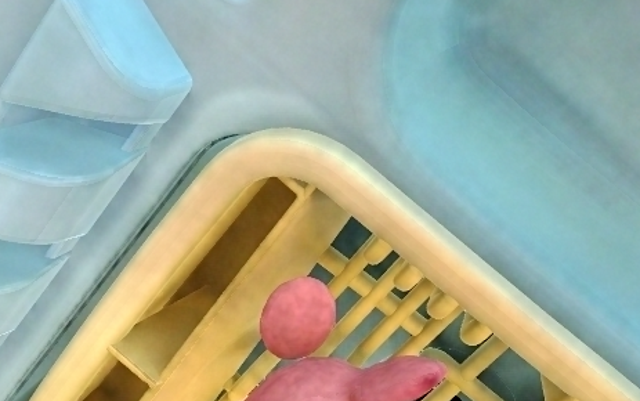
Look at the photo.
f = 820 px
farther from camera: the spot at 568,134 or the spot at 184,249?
The spot at 568,134 is farther.

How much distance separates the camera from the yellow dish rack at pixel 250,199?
Its depth is about 8 inches.

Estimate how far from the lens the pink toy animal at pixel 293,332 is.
The depth is 6 inches.

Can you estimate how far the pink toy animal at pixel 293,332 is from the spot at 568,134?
About 4 inches apart.

